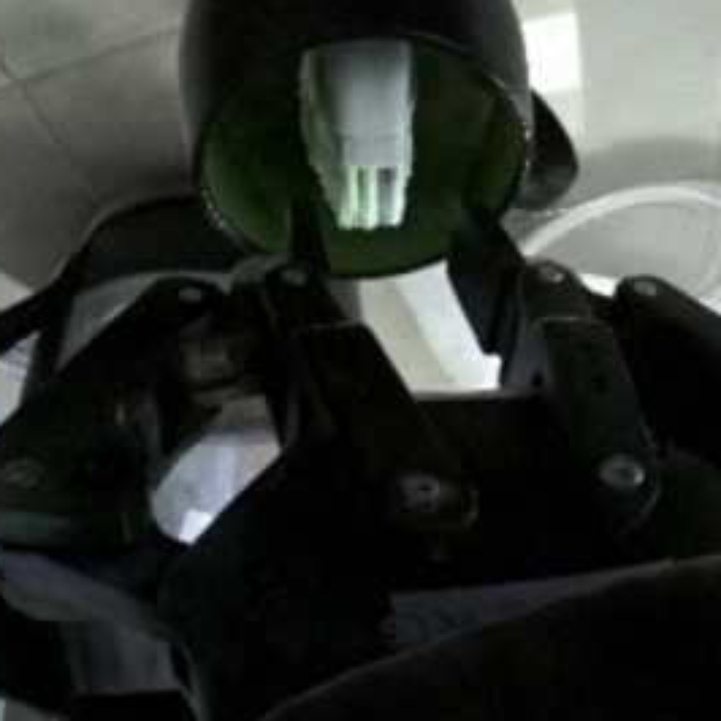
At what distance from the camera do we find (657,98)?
291 millimetres

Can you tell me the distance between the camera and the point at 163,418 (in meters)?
0.123

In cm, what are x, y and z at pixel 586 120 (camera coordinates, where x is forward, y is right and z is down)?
(30.1, 10.5, -10.4)

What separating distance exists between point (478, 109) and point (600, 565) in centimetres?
17.7

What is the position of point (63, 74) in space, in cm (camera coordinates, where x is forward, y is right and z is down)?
(25.9, -12.2, -11.6)

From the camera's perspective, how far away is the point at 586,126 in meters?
0.303

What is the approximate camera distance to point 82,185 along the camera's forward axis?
0.316 metres

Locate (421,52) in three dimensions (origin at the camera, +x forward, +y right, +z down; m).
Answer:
(0.244, 0.024, -0.111)

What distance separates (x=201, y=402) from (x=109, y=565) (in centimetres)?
4.7

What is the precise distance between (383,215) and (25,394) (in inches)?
6.89

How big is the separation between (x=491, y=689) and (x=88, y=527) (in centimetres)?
5.4

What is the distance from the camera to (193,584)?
0.240 ft

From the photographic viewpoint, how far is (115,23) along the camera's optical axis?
24.0 centimetres

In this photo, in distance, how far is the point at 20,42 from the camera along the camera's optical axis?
241mm

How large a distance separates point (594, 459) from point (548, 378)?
0.020 m

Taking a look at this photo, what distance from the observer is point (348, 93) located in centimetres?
15.5

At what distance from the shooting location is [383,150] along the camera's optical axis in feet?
0.540

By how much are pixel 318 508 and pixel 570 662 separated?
46 millimetres
